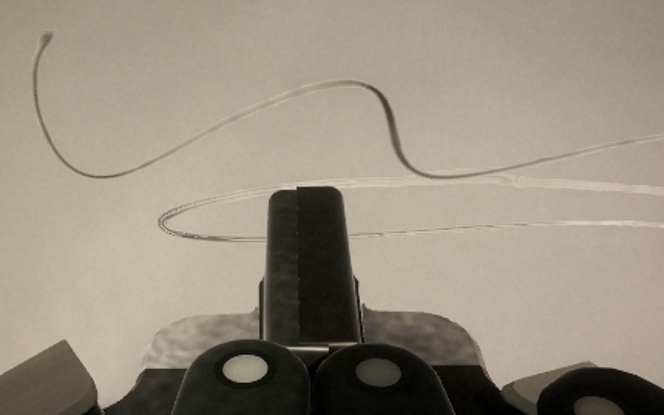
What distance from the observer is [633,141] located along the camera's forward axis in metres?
0.35

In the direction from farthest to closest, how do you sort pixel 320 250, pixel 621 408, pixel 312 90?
pixel 312 90
pixel 320 250
pixel 621 408

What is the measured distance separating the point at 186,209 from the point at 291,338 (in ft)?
0.93

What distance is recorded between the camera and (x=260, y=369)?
7.9 centimetres

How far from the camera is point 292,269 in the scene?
0.10 meters

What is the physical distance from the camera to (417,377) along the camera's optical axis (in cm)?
7.9

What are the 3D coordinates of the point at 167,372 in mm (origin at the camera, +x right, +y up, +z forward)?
(-17, -17, 87)

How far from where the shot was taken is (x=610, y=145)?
0.35 m

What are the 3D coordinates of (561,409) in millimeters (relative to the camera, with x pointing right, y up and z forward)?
(20, -17, 75)

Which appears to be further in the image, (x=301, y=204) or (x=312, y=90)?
(x=312, y=90)

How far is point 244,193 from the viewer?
0.36m

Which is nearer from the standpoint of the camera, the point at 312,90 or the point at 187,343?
the point at 187,343

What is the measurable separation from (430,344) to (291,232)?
0.080 ft

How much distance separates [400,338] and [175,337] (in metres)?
0.02

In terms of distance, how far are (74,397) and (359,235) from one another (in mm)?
306

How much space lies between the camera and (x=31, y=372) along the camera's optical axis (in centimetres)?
7.7

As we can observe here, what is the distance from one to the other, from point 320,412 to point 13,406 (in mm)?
27

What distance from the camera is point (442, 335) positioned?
0.09m

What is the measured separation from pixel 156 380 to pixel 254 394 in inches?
0.56

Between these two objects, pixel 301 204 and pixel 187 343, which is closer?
pixel 187 343

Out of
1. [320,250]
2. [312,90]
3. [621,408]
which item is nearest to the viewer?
[621,408]

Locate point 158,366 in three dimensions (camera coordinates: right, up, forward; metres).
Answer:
(-0.018, -0.016, 0.087)

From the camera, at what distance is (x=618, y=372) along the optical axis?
3.15 inches
